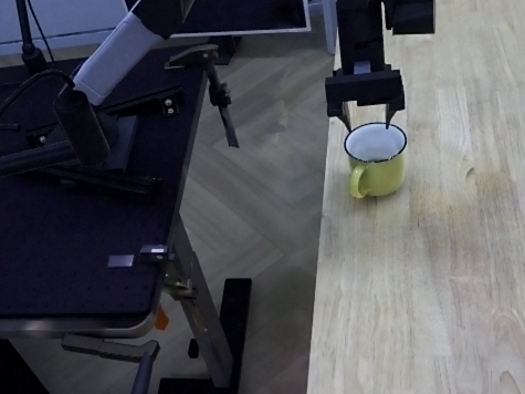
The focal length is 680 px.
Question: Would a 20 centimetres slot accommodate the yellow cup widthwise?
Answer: Yes.

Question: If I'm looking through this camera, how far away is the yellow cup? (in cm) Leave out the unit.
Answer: 113.9

